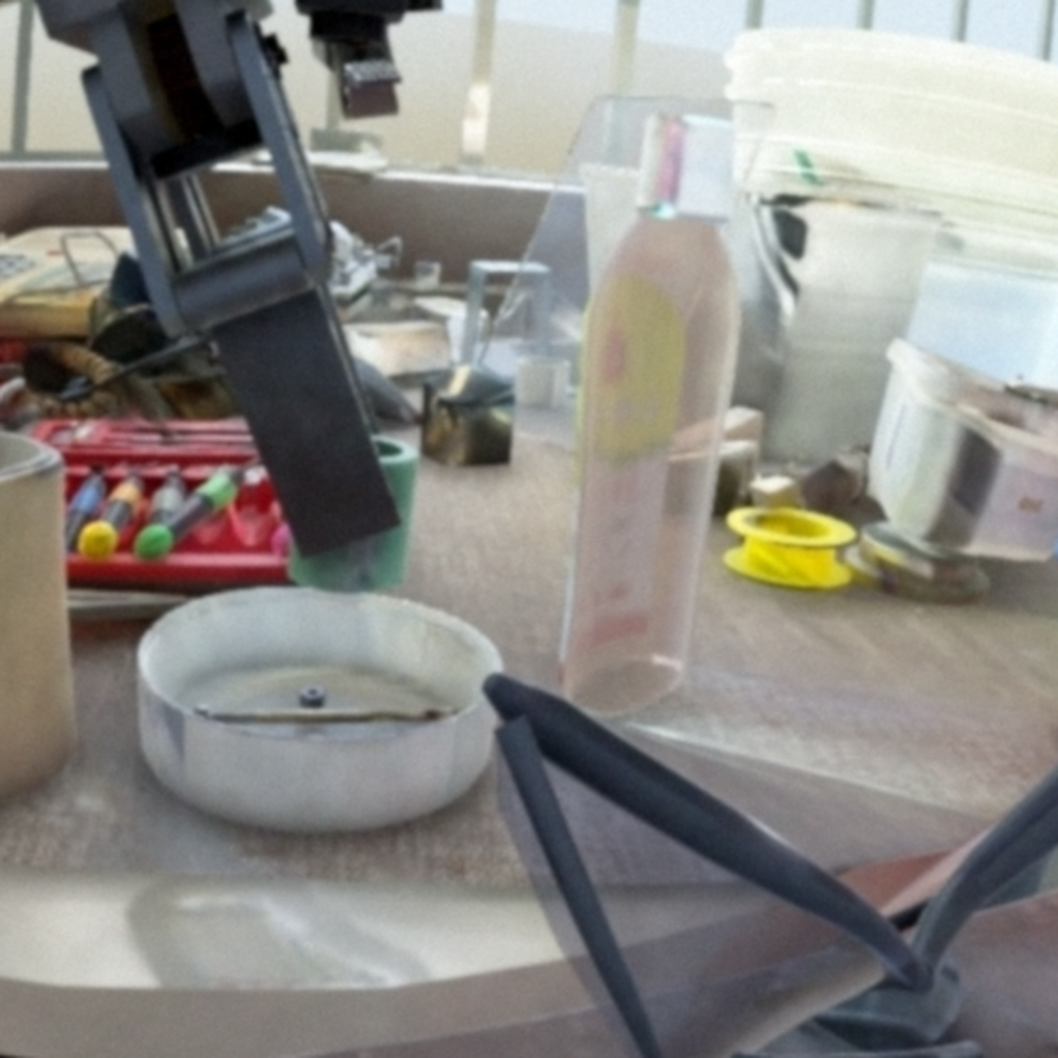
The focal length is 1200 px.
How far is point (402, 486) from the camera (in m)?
0.267
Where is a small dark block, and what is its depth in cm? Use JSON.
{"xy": [477, 432], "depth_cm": 59.4}
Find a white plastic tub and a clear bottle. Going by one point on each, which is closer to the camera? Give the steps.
White plastic tub: at (1018, 453), depth ≈ 43.8 cm
Clear bottle: at (685, 295), depth ≈ 30.5 cm
Comparison: 30.5 < 43.8
Answer: clear bottle
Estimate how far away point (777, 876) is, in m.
0.144
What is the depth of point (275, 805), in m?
0.264
